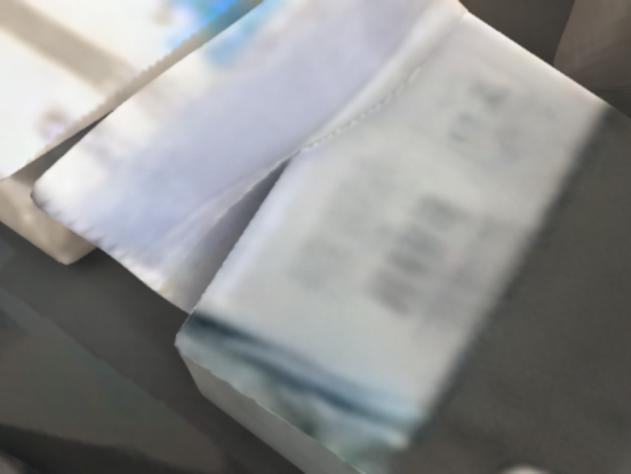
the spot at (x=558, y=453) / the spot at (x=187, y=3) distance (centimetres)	13.3
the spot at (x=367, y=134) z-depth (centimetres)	32.9
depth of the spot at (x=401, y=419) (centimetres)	30.4
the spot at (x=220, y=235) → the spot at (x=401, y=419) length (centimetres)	6.8
